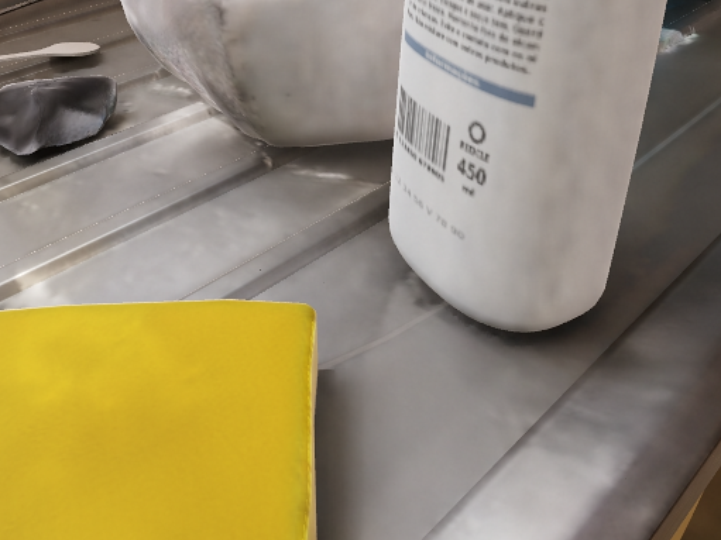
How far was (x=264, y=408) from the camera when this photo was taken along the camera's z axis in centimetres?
13.8

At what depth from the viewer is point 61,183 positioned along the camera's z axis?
0.837 ft

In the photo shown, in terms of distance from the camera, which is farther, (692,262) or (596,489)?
(692,262)

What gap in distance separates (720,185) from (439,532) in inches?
6.65

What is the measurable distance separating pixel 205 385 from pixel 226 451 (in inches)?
0.70

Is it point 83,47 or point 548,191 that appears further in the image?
point 83,47

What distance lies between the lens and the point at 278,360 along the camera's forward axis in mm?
149

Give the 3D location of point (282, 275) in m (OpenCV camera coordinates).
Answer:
(-0.023, 0.002, 0.210)

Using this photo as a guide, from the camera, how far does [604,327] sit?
185 mm

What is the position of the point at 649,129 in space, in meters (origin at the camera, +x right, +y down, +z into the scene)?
(0.117, -0.057, 0.280)

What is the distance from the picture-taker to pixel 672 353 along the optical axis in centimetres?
16.9

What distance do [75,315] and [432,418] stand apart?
0.283 feet

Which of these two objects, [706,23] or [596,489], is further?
[706,23]

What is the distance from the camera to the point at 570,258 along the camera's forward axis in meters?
0.165

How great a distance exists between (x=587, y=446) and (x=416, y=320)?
0.193ft

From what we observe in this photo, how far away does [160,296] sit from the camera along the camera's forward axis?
0.669ft

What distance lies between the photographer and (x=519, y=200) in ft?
0.512
